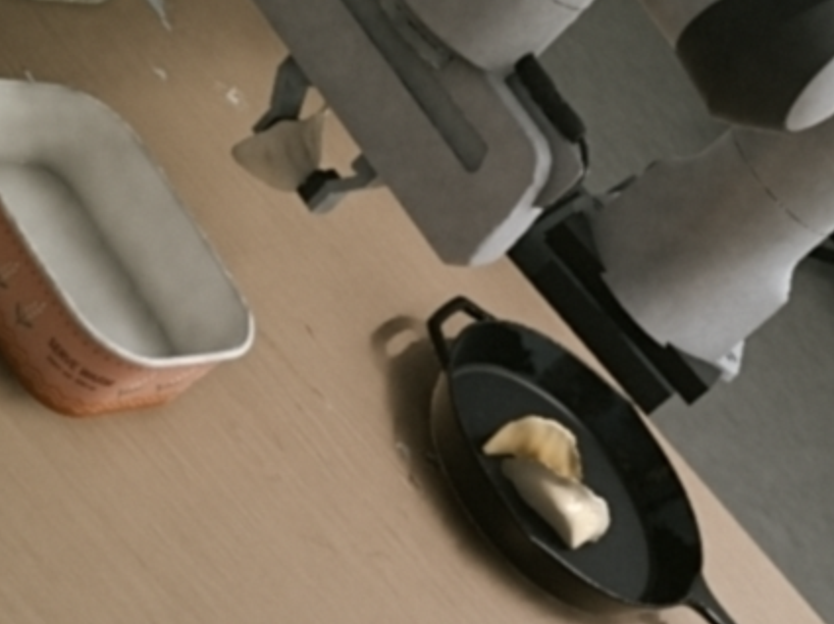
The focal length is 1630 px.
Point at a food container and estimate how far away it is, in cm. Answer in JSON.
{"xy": [89, 254], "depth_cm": 81.2}
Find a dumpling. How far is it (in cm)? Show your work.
Pixel: (271, 157)
Opposite edges: (276, 124), (304, 182)
Size in the image = sqrt((304 - 276)^2 + (182 - 124)^2) = 64 px
Real size ≈ 3.1 cm
Distance from the camera = focal length * real size / size in the image = 1630 * 3.1 / 64 = 79.0 cm
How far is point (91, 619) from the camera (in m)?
0.674
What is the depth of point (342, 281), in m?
0.991
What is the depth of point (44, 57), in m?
0.907
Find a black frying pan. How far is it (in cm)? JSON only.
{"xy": [509, 367], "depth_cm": 105.9}
